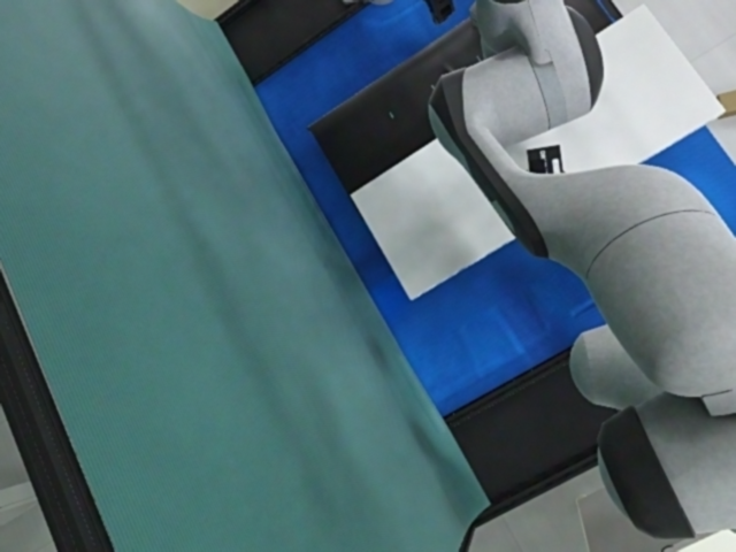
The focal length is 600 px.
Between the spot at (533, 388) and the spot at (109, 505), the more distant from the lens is the spot at (533, 388).
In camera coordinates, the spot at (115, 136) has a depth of sixty-five centimetres.
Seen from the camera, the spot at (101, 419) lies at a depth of forty centimetres.
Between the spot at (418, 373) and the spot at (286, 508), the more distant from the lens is the spot at (418, 373).
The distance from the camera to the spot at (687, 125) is ninety-two centimetres.
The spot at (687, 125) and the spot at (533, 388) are fifty-two centimetres apart.
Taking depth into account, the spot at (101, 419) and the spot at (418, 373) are eighty-three centimetres apart.
